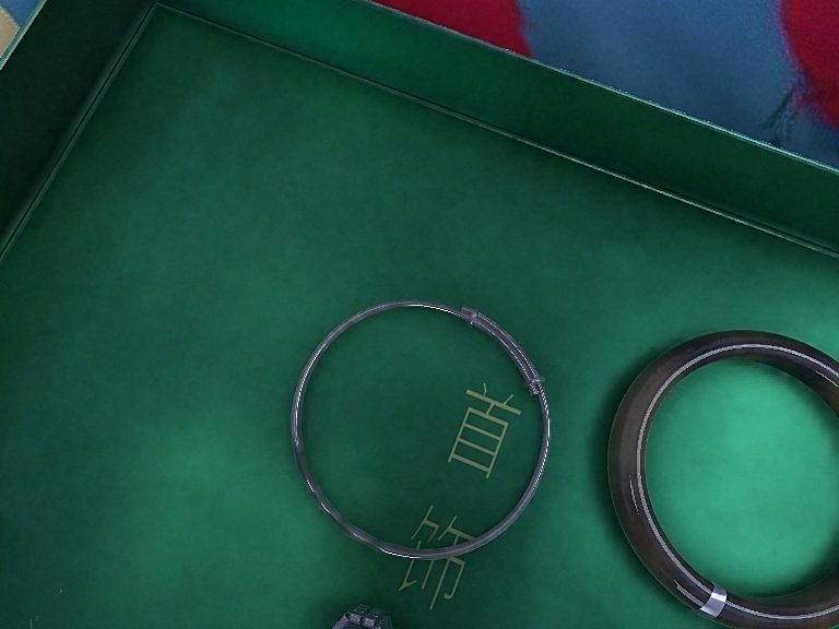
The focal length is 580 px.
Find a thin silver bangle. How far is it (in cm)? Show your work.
Location: (518, 358)
Endpoints: (291, 430), (551, 430)
Apparent span = 551 - 291 = 260 px
Actual span ~ 6.9 cm
Depth = focal length * actual span / apparent span = 580 * 6.9 / 260 = 15.4 cm
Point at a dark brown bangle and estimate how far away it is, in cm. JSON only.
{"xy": [771, 349], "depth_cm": 15.3}
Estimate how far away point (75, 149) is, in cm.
17.6
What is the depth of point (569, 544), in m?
0.15
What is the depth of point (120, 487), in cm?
15.4
